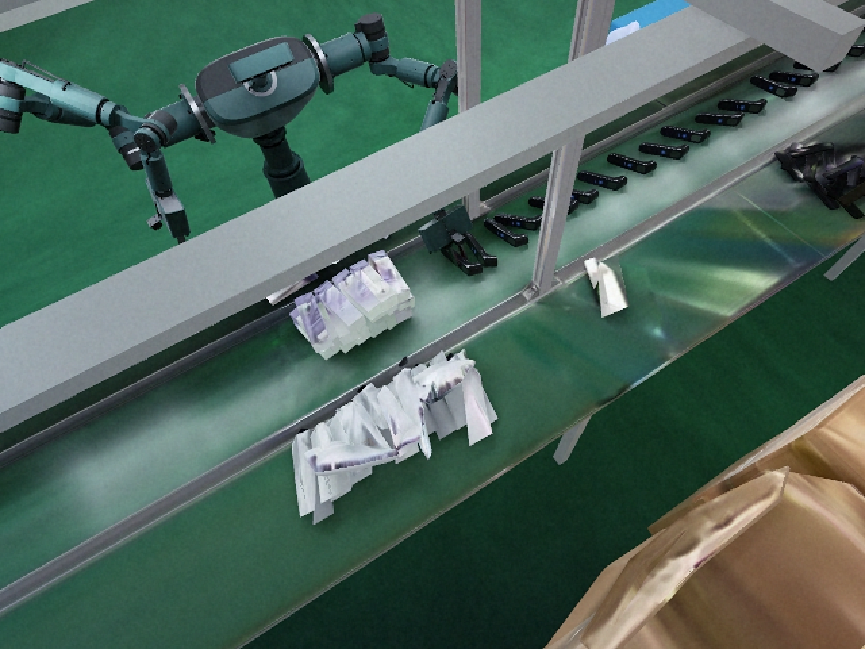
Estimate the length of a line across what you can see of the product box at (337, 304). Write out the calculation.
True span ≈ 16.5 cm
Edges: (319, 286), (360, 327)
Span in pixels = √((360 − 319)² + (327 − 286)²) = 58 px
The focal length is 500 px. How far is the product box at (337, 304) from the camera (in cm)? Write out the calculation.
Depth = focal length × true span ÷ span in pixels = 500 × 16.5 ÷ 58 = 142.2 cm
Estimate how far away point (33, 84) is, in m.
1.031
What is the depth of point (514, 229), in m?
1.580
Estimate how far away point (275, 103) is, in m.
1.382
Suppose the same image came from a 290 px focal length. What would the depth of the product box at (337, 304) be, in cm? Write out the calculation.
Depth = focal length × true span ÷ span in pixels = 290 × 16.5 ÷ 58 = 82.5 cm
